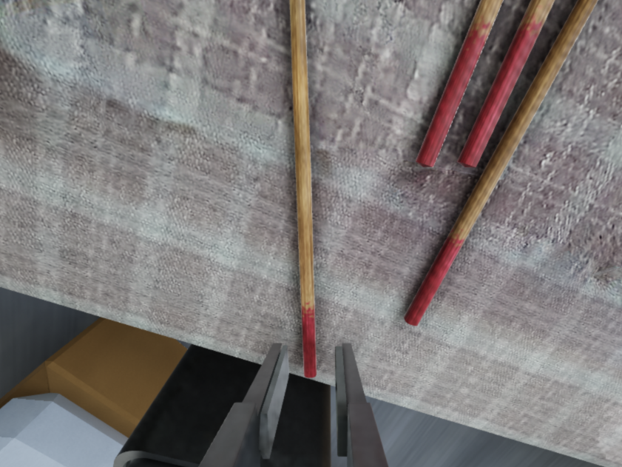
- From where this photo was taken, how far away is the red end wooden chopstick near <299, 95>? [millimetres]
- The red end wooden chopstick near <299, 95> sits about 101 mm away.
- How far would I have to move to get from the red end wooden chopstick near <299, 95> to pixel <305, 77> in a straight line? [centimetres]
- They're about 0.6 cm apart.
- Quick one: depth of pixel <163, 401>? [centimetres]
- I'd estimate 22.5 cm.
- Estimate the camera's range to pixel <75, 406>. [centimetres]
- It's about 76.9 cm away.
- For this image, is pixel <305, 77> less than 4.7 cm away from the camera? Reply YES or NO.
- NO.
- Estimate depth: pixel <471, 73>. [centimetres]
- That's 9.4 cm.
